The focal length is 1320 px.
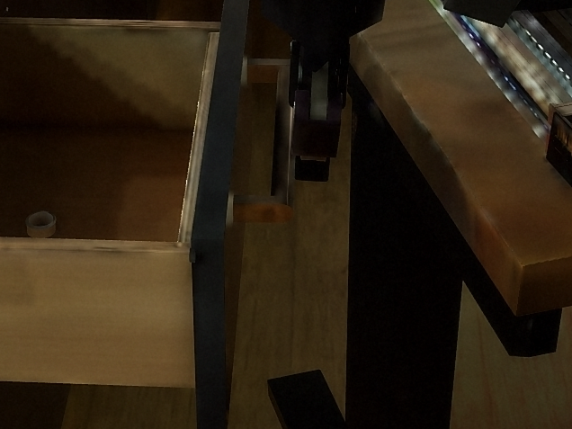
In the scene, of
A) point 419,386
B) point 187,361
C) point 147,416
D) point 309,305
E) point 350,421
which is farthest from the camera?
point 309,305

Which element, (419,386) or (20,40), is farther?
(419,386)

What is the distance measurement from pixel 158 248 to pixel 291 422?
922 millimetres

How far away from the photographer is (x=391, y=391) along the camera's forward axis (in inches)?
48.56

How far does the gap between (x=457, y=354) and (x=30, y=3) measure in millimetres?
848

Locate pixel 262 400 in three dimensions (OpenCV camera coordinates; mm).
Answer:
(-33, 256, 1823)

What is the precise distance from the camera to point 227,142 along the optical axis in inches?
30.44

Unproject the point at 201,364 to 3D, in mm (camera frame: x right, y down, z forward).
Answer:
(-48, 86, 754)

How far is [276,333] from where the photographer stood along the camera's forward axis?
6.343ft

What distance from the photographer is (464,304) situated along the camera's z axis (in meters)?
1.990

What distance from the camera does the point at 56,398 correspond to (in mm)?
1593

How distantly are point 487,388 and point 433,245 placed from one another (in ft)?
2.490

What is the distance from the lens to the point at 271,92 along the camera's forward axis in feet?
8.105

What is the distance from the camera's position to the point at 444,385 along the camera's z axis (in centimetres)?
125.1

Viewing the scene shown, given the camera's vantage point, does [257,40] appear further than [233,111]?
Yes

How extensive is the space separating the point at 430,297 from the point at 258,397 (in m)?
0.698

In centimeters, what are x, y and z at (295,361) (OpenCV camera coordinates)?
(1.3, 21.0, 188.5)

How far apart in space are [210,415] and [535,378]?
116.2 centimetres

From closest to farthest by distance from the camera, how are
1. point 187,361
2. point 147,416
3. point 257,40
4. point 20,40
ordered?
point 187,361
point 20,40
point 147,416
point 257,40

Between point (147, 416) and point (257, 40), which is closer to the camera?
point (147, 416)

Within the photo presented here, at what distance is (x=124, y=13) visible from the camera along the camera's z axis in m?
2.075

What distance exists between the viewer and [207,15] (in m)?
2.709

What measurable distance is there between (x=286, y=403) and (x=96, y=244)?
944 millimetres
